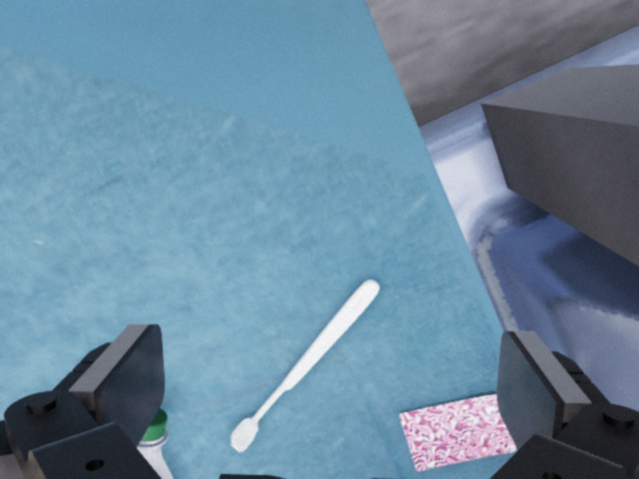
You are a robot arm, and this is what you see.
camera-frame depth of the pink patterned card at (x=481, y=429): 492 mm.
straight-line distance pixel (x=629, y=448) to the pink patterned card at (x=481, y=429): 429 mm.
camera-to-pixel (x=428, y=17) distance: 1102 mm.
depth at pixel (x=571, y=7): 1094 mm.
